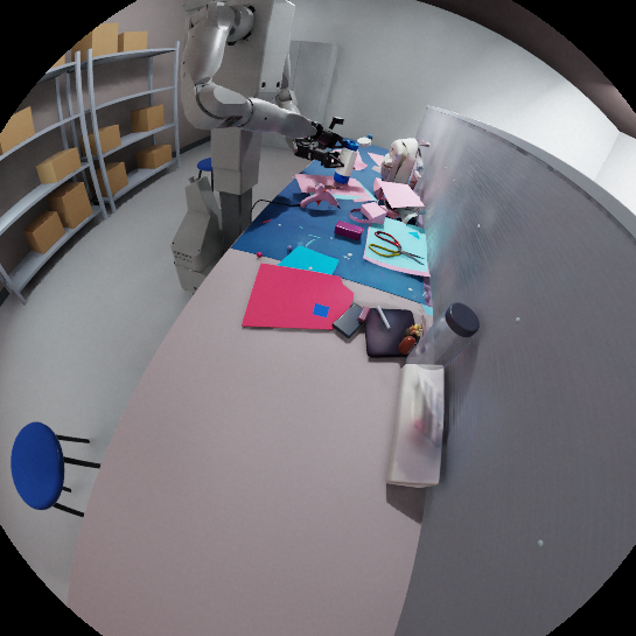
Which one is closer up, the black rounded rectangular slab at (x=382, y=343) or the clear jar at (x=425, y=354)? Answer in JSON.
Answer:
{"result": "clear jar"}
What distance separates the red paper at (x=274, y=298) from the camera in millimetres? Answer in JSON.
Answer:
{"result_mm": 592}
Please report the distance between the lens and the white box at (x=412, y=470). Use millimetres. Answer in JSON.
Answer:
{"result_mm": 362}
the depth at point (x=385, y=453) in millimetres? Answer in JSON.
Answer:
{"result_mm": 418}
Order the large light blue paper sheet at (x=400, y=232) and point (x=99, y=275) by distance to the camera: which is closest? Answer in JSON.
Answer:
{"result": "large light blue paper sheet at (x=400, y=232)"}
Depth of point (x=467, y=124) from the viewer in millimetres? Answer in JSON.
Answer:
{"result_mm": 622}
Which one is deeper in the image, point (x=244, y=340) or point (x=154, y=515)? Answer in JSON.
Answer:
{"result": "point (x=244, y=340)"}
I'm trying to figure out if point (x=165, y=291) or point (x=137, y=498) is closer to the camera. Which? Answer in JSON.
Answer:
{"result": "point (x=137, y=498)"}
